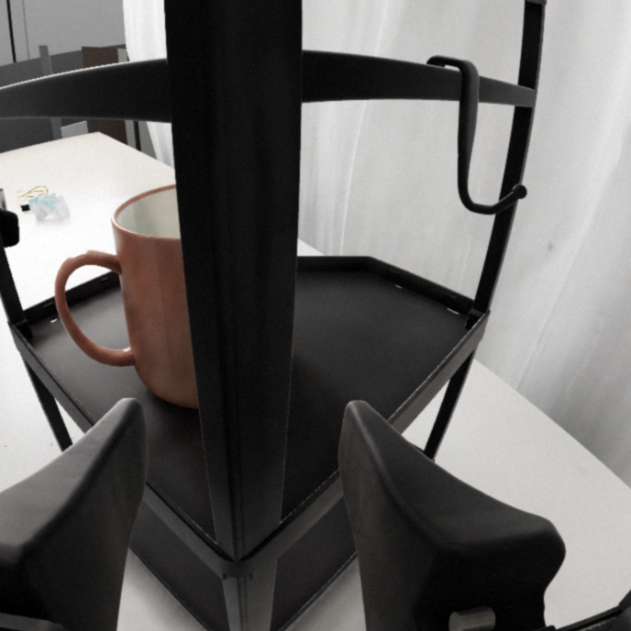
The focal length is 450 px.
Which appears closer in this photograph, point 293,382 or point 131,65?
point 131,65

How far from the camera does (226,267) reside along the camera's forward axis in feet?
0.25

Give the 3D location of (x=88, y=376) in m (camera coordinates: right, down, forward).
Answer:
(-0.123, 0.032, 0.220)

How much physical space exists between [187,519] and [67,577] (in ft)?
0.31

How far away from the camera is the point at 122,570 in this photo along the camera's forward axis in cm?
8.4

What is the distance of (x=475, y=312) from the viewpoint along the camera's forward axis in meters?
0.28

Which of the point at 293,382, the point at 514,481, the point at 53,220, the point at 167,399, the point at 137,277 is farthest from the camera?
the point at 53,220

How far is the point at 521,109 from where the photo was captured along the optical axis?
0.708ft

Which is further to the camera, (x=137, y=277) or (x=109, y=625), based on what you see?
(x=137, y=277)

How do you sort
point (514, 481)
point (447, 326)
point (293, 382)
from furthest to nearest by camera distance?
point (514, 481) → point (447, 326) → point (293, 382)

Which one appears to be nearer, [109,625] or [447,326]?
[109,625]

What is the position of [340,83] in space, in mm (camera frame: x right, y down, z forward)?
(6, -46, 81)

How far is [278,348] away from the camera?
9.9cm

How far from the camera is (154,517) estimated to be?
309 millimetres

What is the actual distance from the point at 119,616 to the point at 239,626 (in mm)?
142

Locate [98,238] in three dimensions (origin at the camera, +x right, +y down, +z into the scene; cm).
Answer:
(-41.2, -15.7, 78.6)

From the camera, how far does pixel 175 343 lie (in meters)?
0.18

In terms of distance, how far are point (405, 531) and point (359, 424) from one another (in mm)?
38

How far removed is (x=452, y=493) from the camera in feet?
0.24

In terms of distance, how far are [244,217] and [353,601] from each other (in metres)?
0.31

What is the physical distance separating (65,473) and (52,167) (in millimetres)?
1628

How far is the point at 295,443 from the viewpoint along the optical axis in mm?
195

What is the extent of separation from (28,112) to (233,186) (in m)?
0.08
